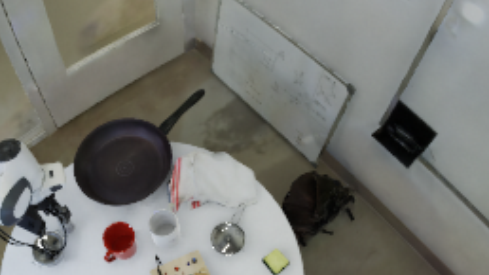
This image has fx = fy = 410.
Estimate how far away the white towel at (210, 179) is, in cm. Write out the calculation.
Actual size ≈ 26.0 cm
Endpoints: (168, 183), (253, 176)
Size in pixels = √((253 - 168)² + (183 - 176)²) = 85 px
Distance from the camera = focal length · actual size / size in pixels = 410 · 26.0 / 85 = 125.4 cm
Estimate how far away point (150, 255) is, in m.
1.105
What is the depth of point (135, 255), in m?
1.098
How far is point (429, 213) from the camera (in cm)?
180.3
